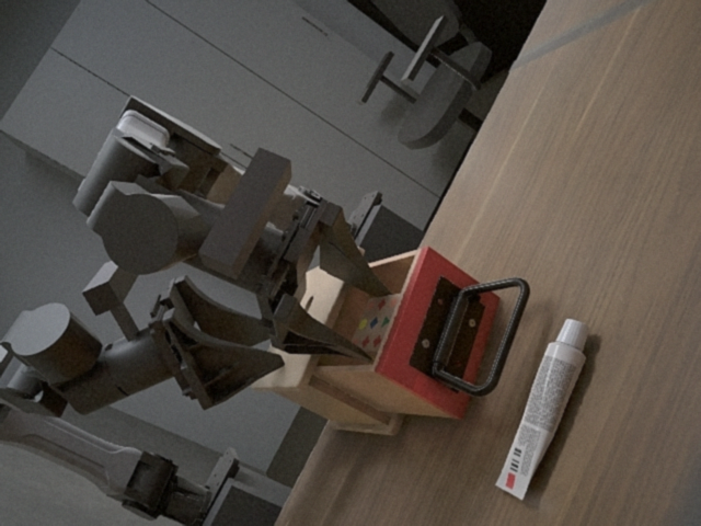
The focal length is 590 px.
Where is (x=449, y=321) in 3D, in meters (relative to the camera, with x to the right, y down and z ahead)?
(0.080, 0.048, 0.480)

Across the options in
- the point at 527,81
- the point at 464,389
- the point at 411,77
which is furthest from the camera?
the point at 411,77

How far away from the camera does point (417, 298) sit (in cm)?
47.5

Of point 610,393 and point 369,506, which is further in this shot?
point 369,506

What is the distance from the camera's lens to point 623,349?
0.37m

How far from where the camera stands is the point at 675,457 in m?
0.31

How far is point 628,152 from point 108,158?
418mm

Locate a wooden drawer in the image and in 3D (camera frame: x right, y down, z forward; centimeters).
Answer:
(427,367), at (6.1, 8.3, 46.7)

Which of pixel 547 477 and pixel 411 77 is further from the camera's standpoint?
pixel 411 77

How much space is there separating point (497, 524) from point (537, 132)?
0.41 metres

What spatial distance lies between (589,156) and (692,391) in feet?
0.85

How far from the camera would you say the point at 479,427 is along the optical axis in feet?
1.50

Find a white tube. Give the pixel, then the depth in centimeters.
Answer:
[558,354], 38.8 centimeters

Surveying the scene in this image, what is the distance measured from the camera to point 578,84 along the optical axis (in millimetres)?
602

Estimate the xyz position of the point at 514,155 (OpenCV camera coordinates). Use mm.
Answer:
(179, -118, 647)

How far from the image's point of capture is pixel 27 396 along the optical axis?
1.950 ft

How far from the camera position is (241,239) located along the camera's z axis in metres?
0.40

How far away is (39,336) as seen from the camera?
0.52m

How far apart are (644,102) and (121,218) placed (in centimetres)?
42.3
